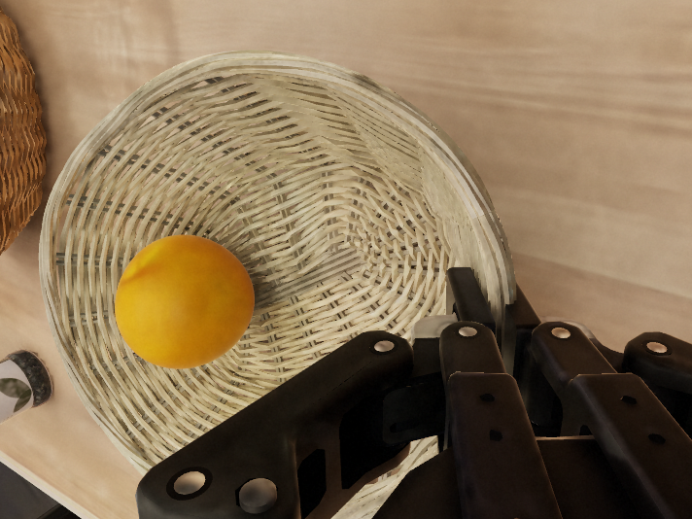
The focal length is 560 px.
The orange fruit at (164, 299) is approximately 2.1 inches in width.
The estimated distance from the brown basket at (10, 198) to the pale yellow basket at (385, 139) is 11.0 inches.
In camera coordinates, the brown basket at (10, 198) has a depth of 13.1 inches.
